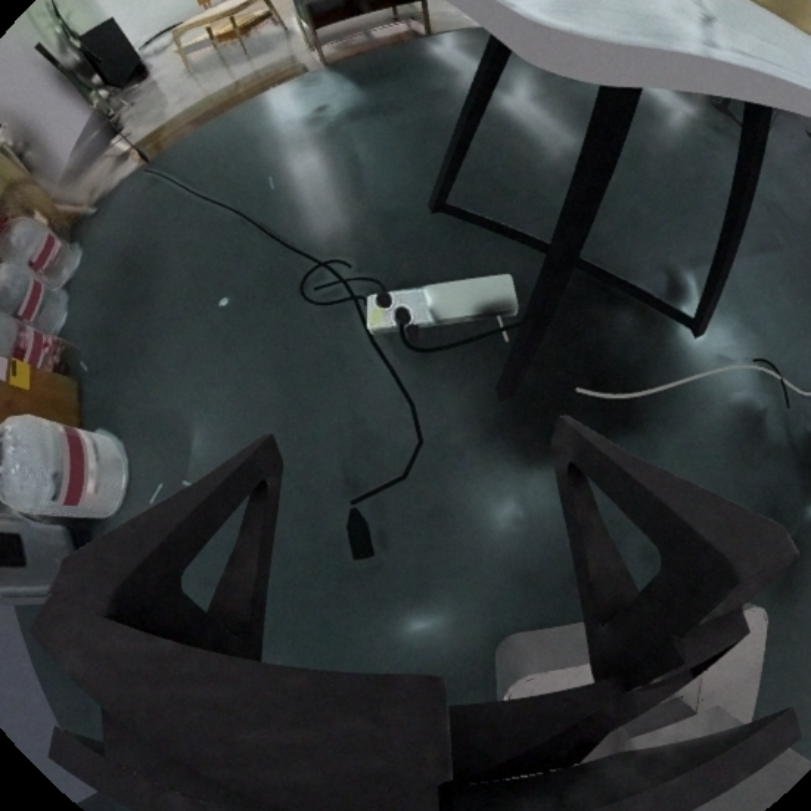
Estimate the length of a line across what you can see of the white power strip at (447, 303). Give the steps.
True size: about 34.0 cm
Endpoints: (367, 314), (516, 294)
Size in pixels = sqrt((516 - 367)^2 + (314 - 294)^2) = 150 px
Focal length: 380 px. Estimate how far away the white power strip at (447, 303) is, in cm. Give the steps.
Distance = focal length * true size / size in pixels = 380 * 34.0 / 150 = 86.1 cm
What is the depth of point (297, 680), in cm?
3.4
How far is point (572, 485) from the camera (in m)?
0.101
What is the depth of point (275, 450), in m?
0.111
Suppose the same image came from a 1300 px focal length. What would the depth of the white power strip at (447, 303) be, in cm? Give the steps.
Distance = focal length * true size / size in pixels = 1300 * 34.0 / 150 = 294.7 cm
